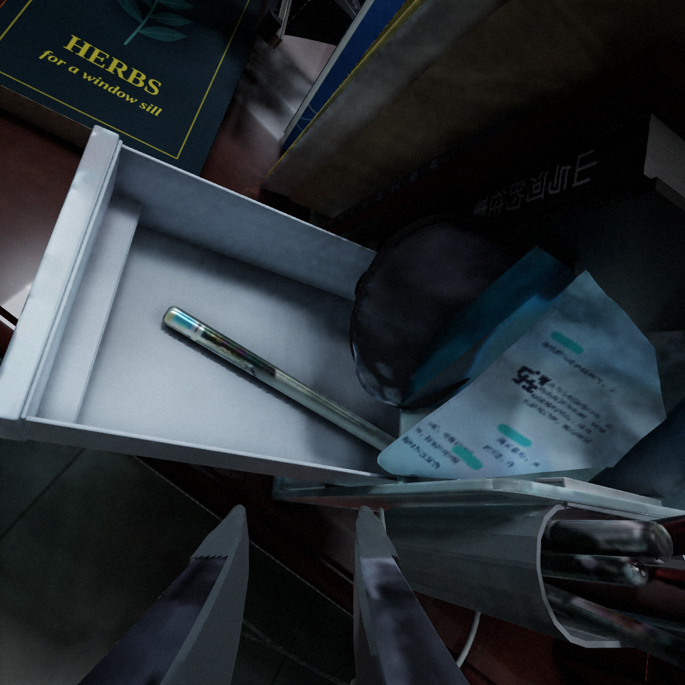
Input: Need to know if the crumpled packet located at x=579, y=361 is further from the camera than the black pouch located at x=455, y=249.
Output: No
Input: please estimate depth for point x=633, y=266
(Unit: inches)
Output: Close to 8.1 in.
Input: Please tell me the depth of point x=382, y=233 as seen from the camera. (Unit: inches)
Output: The depth is 11.7 in.
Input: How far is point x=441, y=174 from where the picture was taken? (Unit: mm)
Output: Point x=441, y=174 sits about 223 mm away.
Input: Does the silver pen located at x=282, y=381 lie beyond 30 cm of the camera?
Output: No
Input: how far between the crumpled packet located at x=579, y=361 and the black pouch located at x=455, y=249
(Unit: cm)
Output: ~7.0 cm
